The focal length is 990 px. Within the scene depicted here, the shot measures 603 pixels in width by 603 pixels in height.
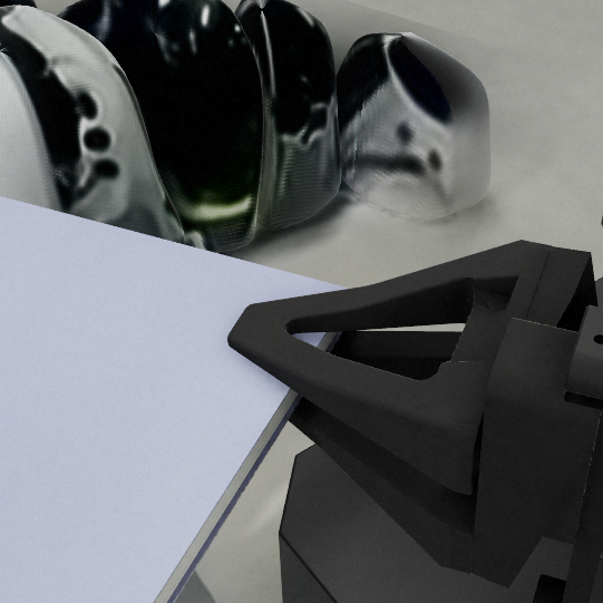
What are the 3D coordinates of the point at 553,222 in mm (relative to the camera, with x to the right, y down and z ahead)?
(399, -125, 1568)

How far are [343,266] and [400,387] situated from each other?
128.2 cm

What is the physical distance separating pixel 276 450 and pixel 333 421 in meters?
1.017

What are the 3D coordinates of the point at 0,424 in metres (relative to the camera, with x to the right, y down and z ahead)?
(-0.073, 0.030, 0.243)

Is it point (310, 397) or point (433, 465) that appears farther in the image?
point (310, 397)

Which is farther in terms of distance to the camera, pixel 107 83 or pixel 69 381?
pixel 107 83

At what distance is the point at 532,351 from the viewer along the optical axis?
0.193 m

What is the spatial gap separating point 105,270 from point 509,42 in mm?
1823

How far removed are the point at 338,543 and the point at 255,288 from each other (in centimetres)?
63.6

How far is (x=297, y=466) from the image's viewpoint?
93.0 centimetres

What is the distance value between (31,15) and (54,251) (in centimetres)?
111.6

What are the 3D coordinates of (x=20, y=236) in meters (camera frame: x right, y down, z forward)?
(-0.084, -0.019, 0.297)

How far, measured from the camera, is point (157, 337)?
0.261m

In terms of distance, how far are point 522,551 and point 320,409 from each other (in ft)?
0.197

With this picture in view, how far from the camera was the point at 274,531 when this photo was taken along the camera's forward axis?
116.7 cm

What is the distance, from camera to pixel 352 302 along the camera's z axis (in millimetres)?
254

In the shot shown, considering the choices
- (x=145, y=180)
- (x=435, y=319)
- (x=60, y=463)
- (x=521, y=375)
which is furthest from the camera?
(x=145, y=180)

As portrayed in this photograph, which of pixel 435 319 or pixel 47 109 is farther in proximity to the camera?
pixel 47 109

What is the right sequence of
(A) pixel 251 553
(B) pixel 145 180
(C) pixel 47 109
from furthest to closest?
(B) pixel 145 180 → (C) pixel 47 109 → (A) pixel 251 553

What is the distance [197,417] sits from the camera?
0.240 m

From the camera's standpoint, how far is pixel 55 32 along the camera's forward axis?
4.205ft

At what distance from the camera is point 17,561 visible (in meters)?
0.214

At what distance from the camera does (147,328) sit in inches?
10.40
